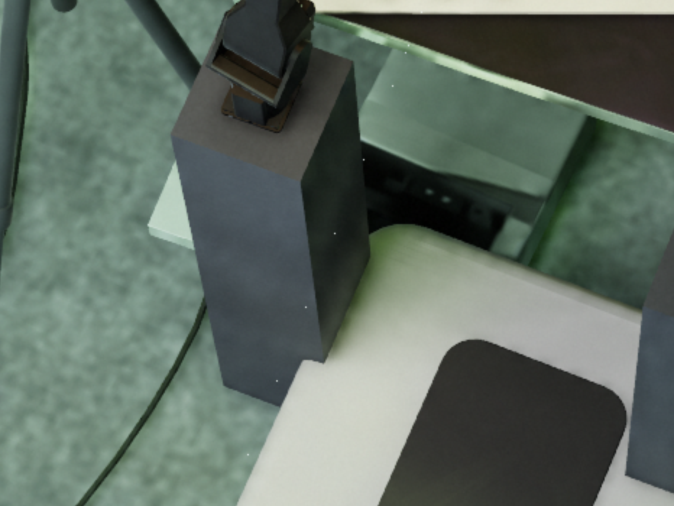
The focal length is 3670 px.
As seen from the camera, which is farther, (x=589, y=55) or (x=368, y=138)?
(x=368, y=138)

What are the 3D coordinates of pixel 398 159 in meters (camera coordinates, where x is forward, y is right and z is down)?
(4.351, 0.073, -0.111)

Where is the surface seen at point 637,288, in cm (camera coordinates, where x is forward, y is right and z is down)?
(438.7, 35.9, 4.2)

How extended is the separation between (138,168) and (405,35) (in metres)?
0.862

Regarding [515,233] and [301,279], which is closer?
[301,279]

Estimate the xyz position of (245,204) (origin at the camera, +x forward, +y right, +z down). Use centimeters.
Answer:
(374.9, -9.4, -4.9)

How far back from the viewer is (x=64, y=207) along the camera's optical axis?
175.40 inches

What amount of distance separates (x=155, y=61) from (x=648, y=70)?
102.2 centimetres

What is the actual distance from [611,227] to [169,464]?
0.603 meters

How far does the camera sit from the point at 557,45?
144.24 inches

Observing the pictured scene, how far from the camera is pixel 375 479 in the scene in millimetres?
4079

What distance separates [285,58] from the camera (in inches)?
138.93

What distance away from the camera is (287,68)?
354.4 centimetres

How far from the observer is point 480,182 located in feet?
14.226

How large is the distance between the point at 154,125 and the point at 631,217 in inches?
23.36

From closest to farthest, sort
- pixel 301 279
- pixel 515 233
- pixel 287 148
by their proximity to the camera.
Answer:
pixel 287 148 < pixel 301 279 < pixel 515 233

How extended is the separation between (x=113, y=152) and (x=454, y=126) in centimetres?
43.0

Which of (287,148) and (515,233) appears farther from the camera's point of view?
(515,233)

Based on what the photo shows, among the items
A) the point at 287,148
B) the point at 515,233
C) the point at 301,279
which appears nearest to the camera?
the point at 287,148

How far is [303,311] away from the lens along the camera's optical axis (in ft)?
13.088

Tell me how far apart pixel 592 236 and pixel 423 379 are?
397 mm

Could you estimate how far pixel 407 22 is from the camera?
12.072ft

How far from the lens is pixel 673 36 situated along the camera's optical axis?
3.662m
